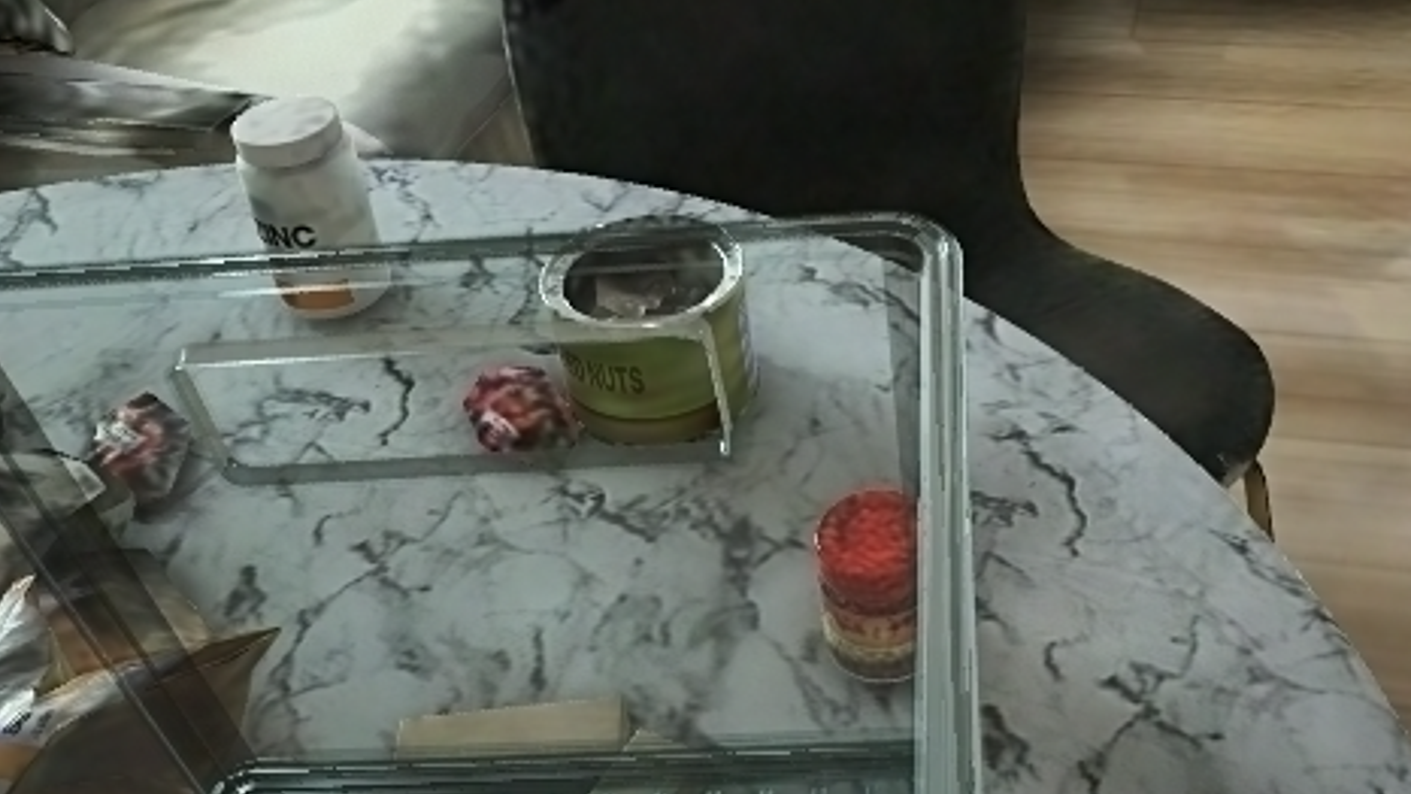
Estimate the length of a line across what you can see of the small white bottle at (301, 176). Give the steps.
Actual size ~ 5.2 cm
Edges: (245, 193), (359, 160)
Size in pixels = sqrt((359 - 245)**2 + (193 - 160)**2) = 119 px
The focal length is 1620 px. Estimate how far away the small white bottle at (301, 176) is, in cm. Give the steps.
Depth = focal length * actual size / size in pixels = 1620 * 5.2 / 119 = 70.8 cm
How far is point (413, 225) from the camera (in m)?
0.84
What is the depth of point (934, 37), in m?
1.33
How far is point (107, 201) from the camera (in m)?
0.87
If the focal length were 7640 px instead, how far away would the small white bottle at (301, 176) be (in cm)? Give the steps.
Depth = focal length * actual size / size in pixels = 7640 * 5.2 / 119 = 333.8 cm
